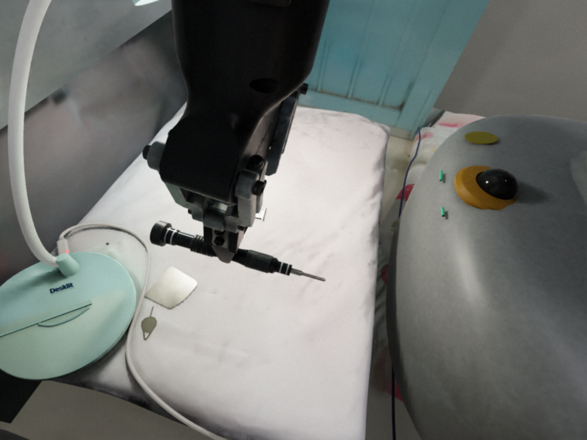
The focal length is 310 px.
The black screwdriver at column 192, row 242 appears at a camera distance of 209 mm.
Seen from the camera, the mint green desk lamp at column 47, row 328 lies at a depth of 270 mm.
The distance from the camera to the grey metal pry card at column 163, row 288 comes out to 323 mm.
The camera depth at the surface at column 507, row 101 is 1118 mm.
